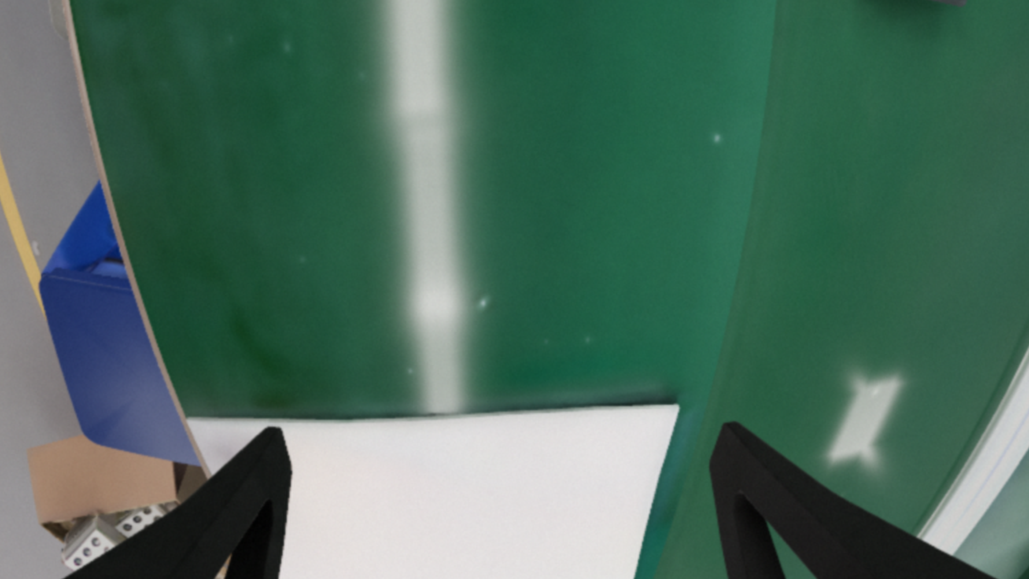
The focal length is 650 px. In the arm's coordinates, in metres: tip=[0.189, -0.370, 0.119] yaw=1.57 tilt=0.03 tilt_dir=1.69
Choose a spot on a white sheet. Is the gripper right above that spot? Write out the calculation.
White sheet: pixel (505, 557)
Spot straight below the gripper: (473, 117)
Error right in the picture ~ 0.026 m
Error up in the picture ~ -0.360 m
Picture right, in the arm's axes = (cos(yaw), sin(yaw)) = (cos(1.57), sin(1.57)) = (0.001, 1.000)
Picture up, in the arm's axes = (-sin(yaw), cos(yaw)) = (-1.000, 0.001)
Move = error right * picture right + error up * picture up = 0.026 * (0.001, 1.000) + (-0.360) * (-1.000, 0.001) = (0.360, 0.026) m
Goal = tip + move = (0.189, -0.370) + (0.360, 0.026) = (0.549, -0.344) m
Distance to move = sqrt(0.360**2 + 0.026**2) = 0.361 m
Lined up (within 0.02 m)? 0.361 >= 0.02, so no
